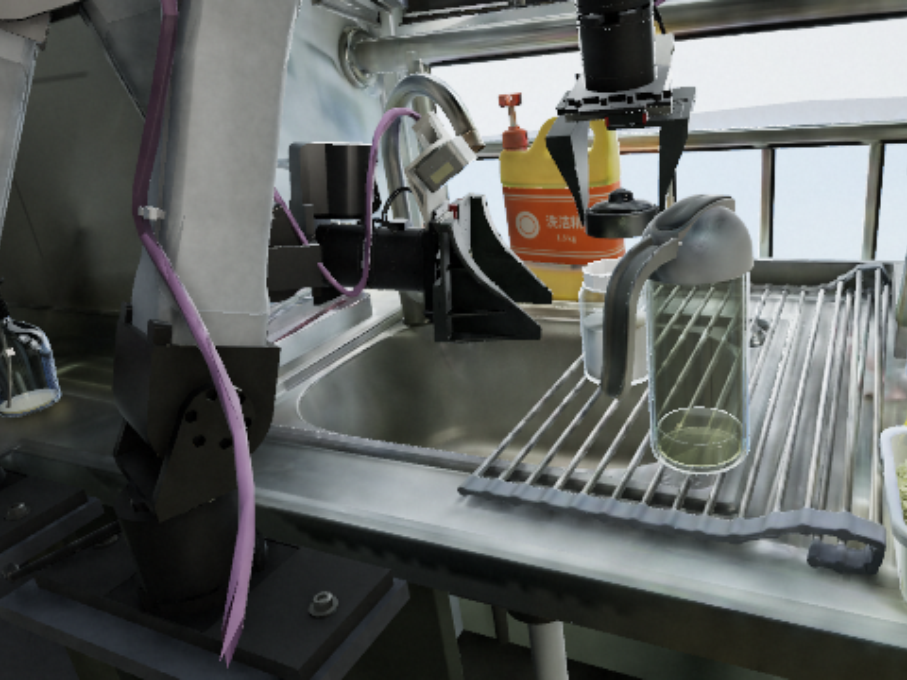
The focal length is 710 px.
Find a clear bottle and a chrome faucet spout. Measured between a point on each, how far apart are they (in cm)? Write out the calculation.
Clear bottle: at (14, 374), depth ~ 69.8 cm
Chrome faucet spout: at (463, 125), depth ~ 68.1 cm
Gap in the image plane ~ 50.6 cm
Depth gap = 69.8 - 68.1 = 1.7 cm
Total distance = sqrt(gap in the image plane**2 + depth gap**2) = sqrt(50.6**2 + 1.7**2) = 50.6 cm
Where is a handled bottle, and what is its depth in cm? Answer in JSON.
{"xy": [701, 323], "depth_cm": 43.2}
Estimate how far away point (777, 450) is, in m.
0.518
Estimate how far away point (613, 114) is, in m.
0.529
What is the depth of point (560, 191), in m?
0.813
